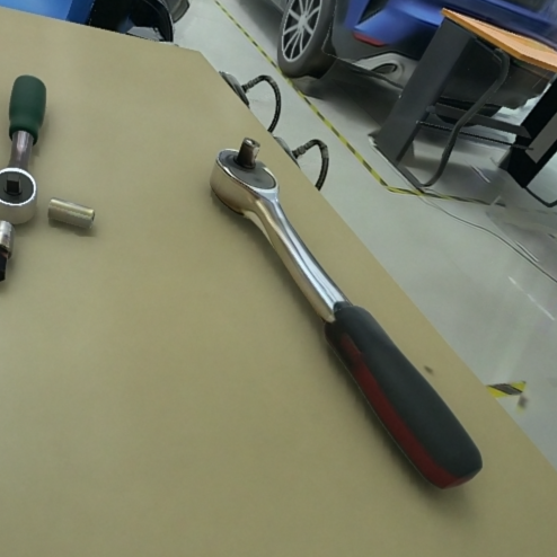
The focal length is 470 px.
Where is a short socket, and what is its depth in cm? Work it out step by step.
Pixel: (85, 218)
Endpoints: (48, 206), (93, 219)
Apparent size = √((93 − 48)² + (219 − 206)²) = 47 px
Physical size ≈ 2.5 cm
Depth = focal length × physical size ÷ apparent size = 470 × 2.5 ÷ 47 = 25.0 cm
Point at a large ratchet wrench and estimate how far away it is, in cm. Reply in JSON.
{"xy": [439, 432], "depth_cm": 20.9}
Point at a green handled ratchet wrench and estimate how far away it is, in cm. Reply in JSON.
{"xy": [24, 112], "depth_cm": 30.7}
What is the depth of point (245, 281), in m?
0.283
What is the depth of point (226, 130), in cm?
43.3
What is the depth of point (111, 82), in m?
0.426
